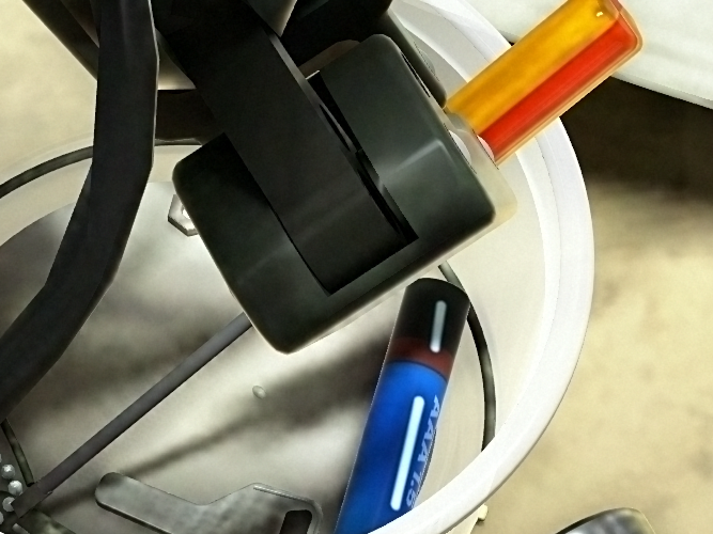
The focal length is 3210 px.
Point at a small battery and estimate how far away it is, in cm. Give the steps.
Location: (406, 444)
Endpoints: (370, 409), (436, 428)
Apparent size = sqrt((436 - 370)^2 + (428 - 409)^2) = 69 px
Real size ≈ 1.1 cm
Distance from the camera = focal length * real size / apparent size = 3210 * 1.1 / 69 = 51.2 cm
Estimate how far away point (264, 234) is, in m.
0.326
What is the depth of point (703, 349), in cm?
51.0
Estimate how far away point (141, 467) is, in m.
0.496
